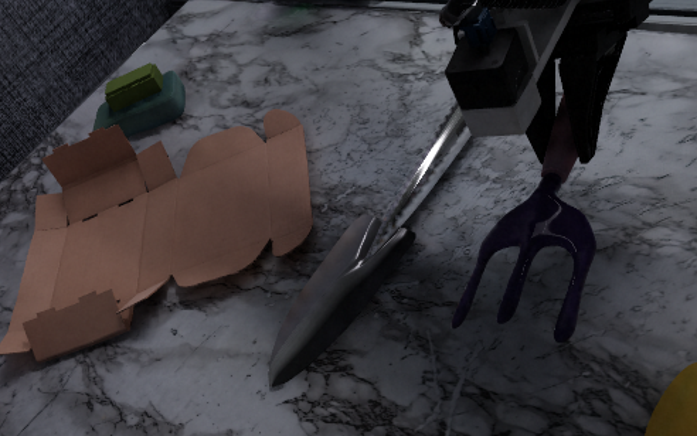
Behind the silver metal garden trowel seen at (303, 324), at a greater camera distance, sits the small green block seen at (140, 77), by 29.5 centimetres.
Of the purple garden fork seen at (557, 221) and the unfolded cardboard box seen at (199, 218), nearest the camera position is the purple garden fork.
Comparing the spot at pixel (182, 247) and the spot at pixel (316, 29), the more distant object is the spot at pixel (316, 29).
